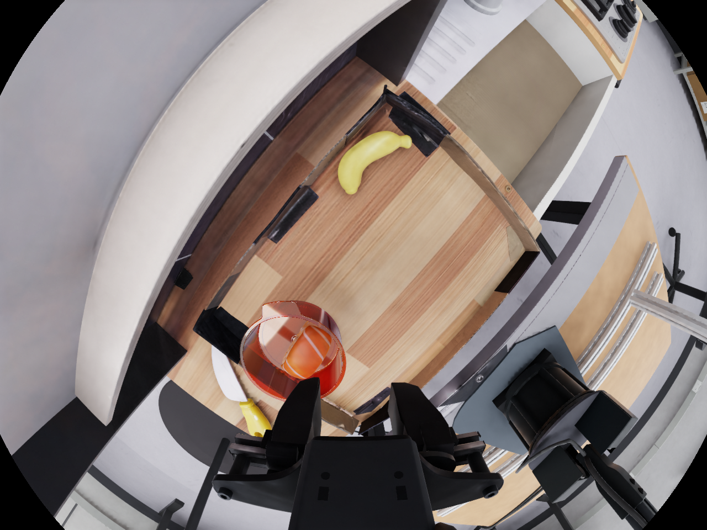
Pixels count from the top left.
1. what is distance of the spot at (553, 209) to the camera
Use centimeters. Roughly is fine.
Maybe 46 centimeters.
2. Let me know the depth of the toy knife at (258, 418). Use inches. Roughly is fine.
Roughly 9 inches.
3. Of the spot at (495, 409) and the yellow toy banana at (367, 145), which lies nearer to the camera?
Pretty sure it's the yellow toy banana at (367, 145).
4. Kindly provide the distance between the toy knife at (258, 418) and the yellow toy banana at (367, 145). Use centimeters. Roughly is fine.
The distance is about 28 centimeters.
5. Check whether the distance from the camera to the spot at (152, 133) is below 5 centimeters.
No.
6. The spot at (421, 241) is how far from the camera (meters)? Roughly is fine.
Somewhere near 0.22 meters.
